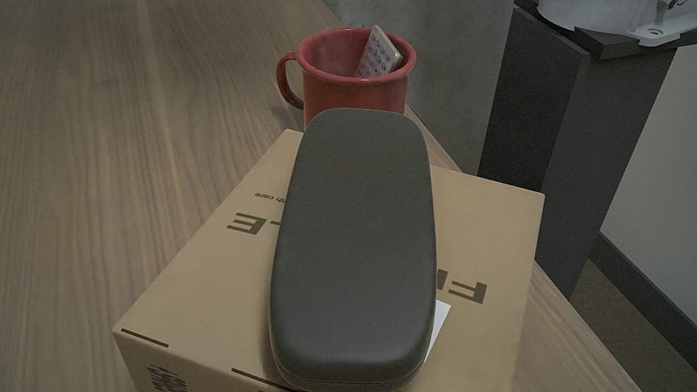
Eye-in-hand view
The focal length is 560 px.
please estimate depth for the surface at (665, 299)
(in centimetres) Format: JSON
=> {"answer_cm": 135.6}
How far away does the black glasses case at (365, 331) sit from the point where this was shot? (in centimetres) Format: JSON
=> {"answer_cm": 18.4}
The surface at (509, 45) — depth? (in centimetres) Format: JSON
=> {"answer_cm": 74.4}
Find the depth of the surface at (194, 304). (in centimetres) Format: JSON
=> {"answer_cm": 22.6}
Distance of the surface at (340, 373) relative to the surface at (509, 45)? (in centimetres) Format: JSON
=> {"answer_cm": 65.8}
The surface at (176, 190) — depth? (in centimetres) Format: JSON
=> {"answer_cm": 41.9}
